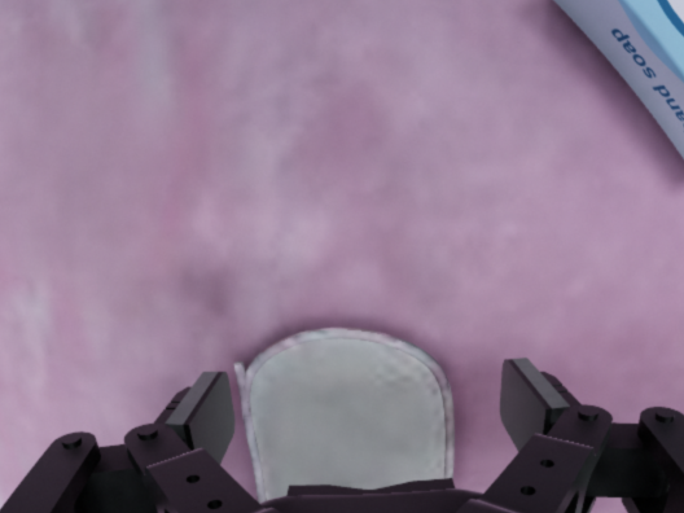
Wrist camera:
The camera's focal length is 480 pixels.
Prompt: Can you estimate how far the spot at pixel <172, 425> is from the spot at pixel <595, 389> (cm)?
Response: 16.8 cm.

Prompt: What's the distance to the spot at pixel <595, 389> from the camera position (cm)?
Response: 18.0 cm.

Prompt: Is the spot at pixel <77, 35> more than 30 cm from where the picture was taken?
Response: No.

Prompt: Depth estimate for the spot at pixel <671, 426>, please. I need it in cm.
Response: 8.3 cm.

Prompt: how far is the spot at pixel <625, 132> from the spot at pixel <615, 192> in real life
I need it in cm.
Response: 2.4 cm.

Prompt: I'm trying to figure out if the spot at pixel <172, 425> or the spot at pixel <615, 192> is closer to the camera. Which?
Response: The spot at pixel <172, 425>.

